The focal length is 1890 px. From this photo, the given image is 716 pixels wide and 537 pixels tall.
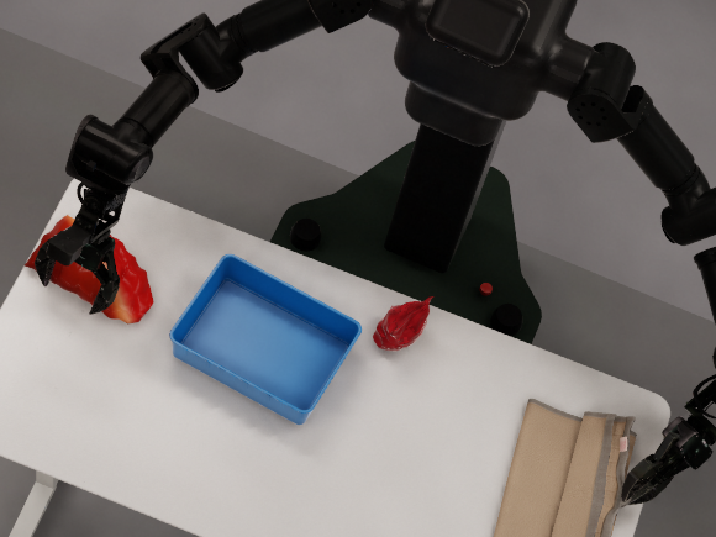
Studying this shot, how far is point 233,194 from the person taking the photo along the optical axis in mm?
4502

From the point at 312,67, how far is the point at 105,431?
65.79 inches

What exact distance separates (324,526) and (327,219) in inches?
40.90

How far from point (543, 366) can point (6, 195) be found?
5.008 ft

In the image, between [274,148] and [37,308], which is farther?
[274,148]

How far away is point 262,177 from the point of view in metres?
4.539

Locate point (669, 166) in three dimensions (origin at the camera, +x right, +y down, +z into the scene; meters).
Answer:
(0.533, -0.175, 3.227)

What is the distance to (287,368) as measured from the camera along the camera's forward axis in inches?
133.83

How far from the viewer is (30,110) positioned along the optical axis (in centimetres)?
453.3

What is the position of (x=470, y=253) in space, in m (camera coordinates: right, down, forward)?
(0.248, -0.033, 4.143)

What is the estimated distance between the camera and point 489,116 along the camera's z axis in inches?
130.39

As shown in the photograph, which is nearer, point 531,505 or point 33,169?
point 531,505

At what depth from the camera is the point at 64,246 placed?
318.1cm

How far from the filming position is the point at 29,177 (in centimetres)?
444.0

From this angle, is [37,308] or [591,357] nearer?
[37,308]

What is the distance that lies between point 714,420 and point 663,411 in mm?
963

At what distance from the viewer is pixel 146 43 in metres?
4.682
